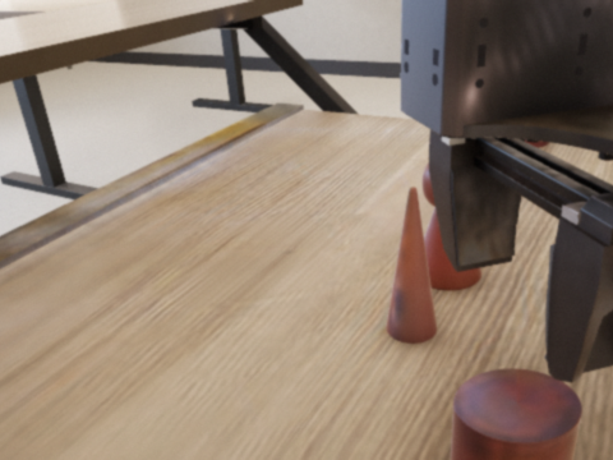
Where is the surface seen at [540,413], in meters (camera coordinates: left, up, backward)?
(-0.074, -0.058, -0.185)

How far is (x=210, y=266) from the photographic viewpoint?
36.2cm

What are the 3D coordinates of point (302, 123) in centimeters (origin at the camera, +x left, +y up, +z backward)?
(0.5, 11.3, -62.1)

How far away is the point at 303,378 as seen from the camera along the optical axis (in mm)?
265

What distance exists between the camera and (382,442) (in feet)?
0.75

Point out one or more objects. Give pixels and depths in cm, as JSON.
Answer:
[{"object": "red cone", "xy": [420, 318], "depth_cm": 27.6}]

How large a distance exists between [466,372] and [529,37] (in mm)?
173

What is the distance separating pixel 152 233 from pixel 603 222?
1.102ft

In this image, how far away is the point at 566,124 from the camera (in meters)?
0.12

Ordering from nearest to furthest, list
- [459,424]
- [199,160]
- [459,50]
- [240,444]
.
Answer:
[459,50] < [459,424] < [240,444] < [199,160]

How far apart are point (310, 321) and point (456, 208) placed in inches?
5.41

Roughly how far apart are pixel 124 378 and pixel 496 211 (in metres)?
0.18

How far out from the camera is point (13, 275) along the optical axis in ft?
1.22

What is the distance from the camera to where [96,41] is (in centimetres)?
40.0

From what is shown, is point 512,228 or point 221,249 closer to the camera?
point 512,228

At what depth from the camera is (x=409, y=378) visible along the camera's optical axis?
0.26 metres

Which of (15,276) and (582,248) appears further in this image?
(15,276)

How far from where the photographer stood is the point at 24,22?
0.51 metres
